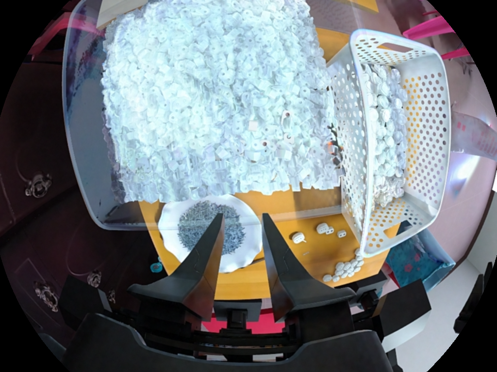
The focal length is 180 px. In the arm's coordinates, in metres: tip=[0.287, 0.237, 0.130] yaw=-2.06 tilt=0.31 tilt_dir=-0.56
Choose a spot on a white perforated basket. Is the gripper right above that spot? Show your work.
White perforated basket: pixel (423, 208)
Going straight down, the gripper lands at: (243, 184)
Gap right in the image ≈ 0.358 m
Gap up in the image ≈ -0.061 m
Image right, in the arm's axes = (cos(yaw), sin(yaw)) = (cos(-2.06), sin(-2.06)) = (-0.470, -0.883)
Image up, in the arm's axes = (-sin(yaw), cos(yaw)) = (0.883, -0.470)
Move = gap right × image right + gap up × image up = 0.358 × (-0.470, -0.883) + (-0.061) × (0.883, -0.470) = (-0.222, -0.287) m
New position = tip + move = (0.287, 0.237) + (-0.222, -0.287) = (0.065, -0.050) m
Distance to move = √((-0.222)² + (-0.287)²) = 0.363 m
Lined up (within 0.02 m)? 0.363 ≥ 0.02, so no
